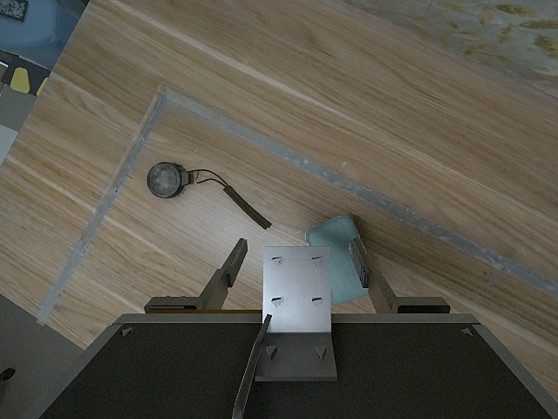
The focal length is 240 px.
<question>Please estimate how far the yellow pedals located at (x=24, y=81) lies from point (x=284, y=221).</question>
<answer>162.6 cm</answer>
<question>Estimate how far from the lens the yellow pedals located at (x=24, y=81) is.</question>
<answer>127.1 cm</answer>
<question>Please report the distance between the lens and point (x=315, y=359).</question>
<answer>8.4 cm</answer>
